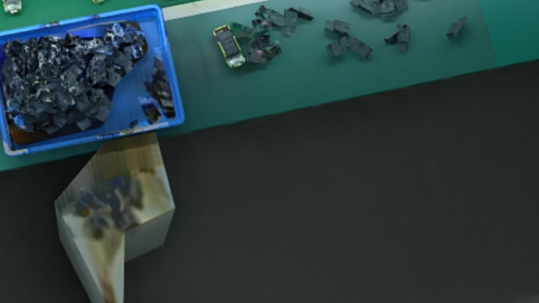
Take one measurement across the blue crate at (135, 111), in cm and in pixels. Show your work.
Actual size ≈ 39.6 cm
Opposite edges: (73, 18), (96, 140)
Size in pixels = √((96 − 73)² + (140 − 18)²) = 124 px
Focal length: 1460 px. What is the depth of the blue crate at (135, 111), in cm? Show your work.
Distance from the camera = focal length × actual size / size in pixels = 1460 × 39.6 / 124 = 466.3 cm
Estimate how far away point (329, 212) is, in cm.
527.1
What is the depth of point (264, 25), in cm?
465.4
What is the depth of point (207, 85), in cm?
461.0
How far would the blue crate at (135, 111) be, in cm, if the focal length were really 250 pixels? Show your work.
Distance from the camera = focal length × actual size / size in pixels = 250 × 39.6 / 124 = 79.8 cm
